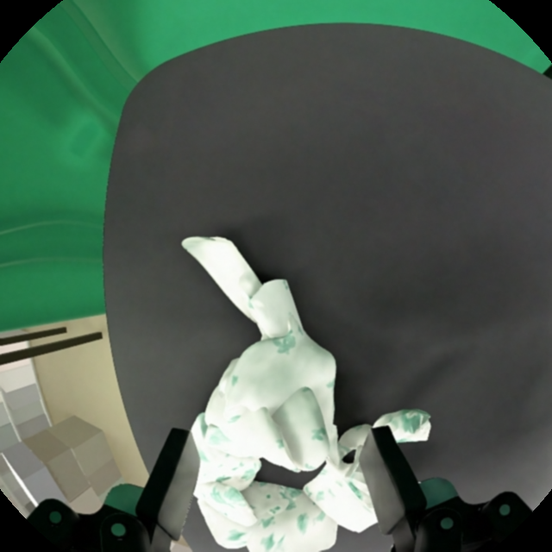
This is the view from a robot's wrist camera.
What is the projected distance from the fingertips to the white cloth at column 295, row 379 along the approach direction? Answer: Approximately 0.034 m.
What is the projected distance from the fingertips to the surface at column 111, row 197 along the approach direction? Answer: Approximately 0.117 m.
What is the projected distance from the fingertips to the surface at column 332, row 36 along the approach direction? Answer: Approximately 0.108 m.
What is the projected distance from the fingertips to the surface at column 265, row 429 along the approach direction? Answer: Approximately 0.015 m.
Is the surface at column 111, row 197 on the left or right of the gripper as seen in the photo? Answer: Left.
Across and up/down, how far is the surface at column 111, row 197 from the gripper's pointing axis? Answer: Left by 0.145 m, up by 0.110 m.
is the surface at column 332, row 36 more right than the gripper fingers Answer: Yes.
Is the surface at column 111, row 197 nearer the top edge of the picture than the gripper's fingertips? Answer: Yes.
